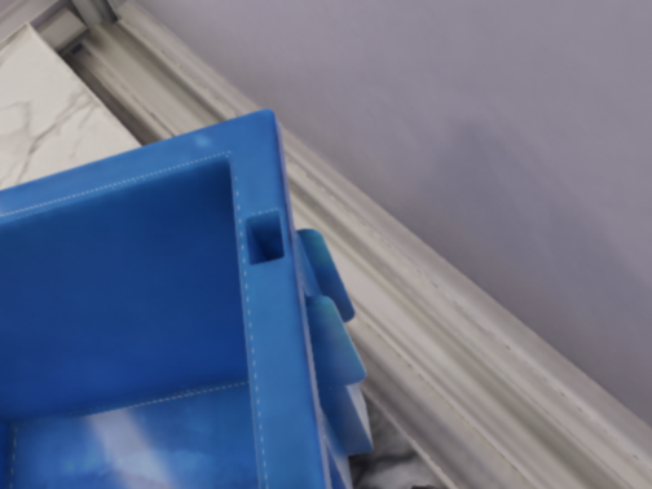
<question>Which of the spot at pixel [254, 373] or the spot at pixel [388, 329] is the shorter distance from the camera?</question>
<answer>The spot at pixel [254, 373].</answer>
<question>What distance is the spot at pixel [51, 128] from the camera at?</question>
<answer>372 millimetres.</answer>
<question>Which one is farther, camera-wise: the spot at pixel [49, 83] or the spot at pixel [219, 223]?</question>
<answer>The spot at pixel [49, 83].</answer>
<question>Please determine how far apart the spot at pixel [388, 329] and the spot at pixel [51, 128] are.</question>
<answer>189 millimetres.</answer>
<question>Based on this photo, what's the distance between the spot at pixel [49, 83] and the spot at pixel [219, 223]?</question>
<answer>238 millimetres.</answer>
<question>If I'm looking through this camera, how far away is the spot at pixel [34, 378]?</question>
<answer>255 millimetres.</answer>
<question>How far from the camera would you say the spot at pixel [88, 378] is?</question>
<answer>260 millimetres.</answer>
<question>Q: distance between the spot at pixel [88, 378] and the spot at pixel [34, 378]?</question>
<answer>19 millimetres.</answer>
